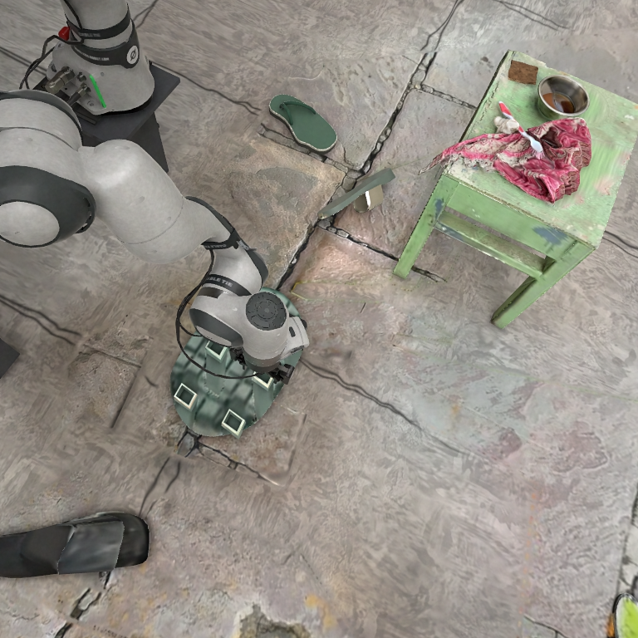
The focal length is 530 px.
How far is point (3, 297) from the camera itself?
4.215 ft

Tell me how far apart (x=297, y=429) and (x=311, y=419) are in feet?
0.125

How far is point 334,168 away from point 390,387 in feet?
2.170

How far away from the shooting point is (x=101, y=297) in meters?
1.311

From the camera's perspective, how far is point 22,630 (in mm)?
1034

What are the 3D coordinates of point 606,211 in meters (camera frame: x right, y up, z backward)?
(0.561, 0.210, -1.033)

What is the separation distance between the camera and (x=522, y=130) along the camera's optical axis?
41.14 inches

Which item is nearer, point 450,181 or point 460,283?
point 450,181

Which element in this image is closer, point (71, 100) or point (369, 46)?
point (71, 100)

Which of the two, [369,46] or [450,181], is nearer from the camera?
[450,181]

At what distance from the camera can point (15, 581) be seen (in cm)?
106.3

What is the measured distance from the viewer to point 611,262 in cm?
151.0

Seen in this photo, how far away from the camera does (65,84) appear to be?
3.516 ft

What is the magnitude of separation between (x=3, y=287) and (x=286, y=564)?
93.8 cm

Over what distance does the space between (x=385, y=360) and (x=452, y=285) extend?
292 millimetres

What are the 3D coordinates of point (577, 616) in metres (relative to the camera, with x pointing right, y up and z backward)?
(0.560, -0.644, -1.147)

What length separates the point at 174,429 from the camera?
3.966ft
